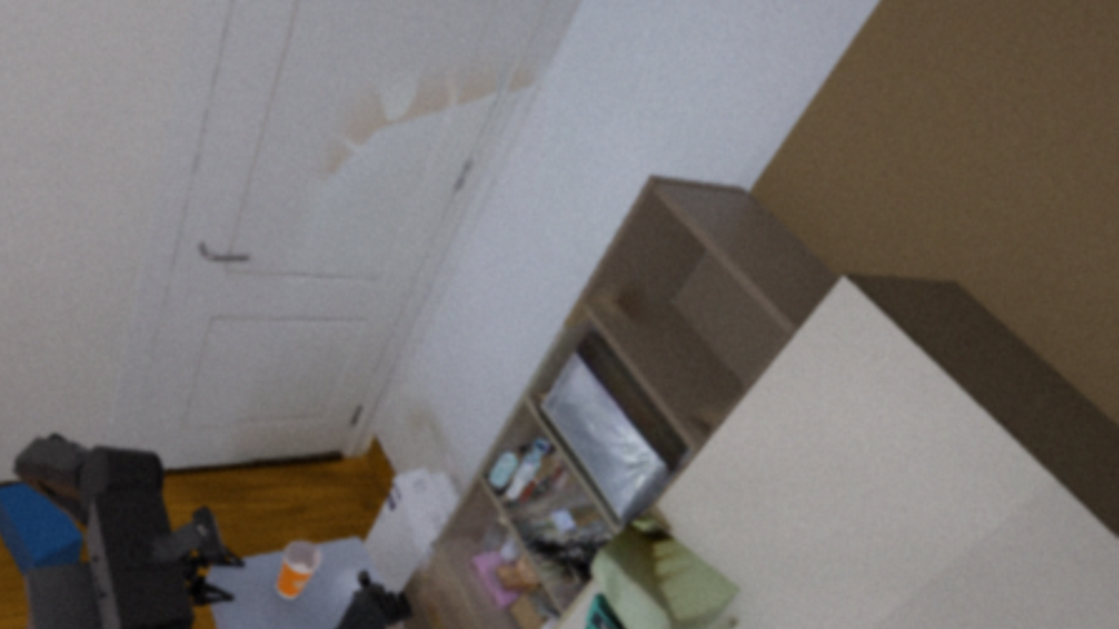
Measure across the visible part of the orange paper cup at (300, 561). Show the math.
True size ≈ 14.6 cm
Edges: (291, 598), (306, 541)
Size in the image = √((306 − 291)² + (598 − 541)²) = 59 px
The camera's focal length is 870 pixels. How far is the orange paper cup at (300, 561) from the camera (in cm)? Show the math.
Distance from the camera = focal length × true size ÷ size in the image = 870 × 14.6 ÷ 59 = 215.3 cm
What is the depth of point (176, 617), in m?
1.363
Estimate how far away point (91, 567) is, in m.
1.492
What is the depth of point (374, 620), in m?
1.695
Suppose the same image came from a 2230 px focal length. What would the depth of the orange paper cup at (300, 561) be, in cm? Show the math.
Distance from the camera = focal length × true size ÷ size in the image = 2230 × 14.6 ÷ 59 = 551.8 cm
